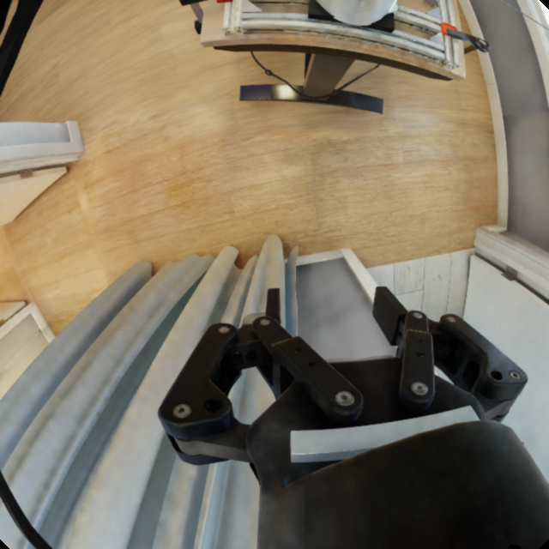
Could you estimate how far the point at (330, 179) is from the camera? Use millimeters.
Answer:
1193 mm
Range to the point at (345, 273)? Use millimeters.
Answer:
1091 mm
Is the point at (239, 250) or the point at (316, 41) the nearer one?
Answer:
The point at (316, 41)
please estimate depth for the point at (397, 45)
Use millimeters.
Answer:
345 mm
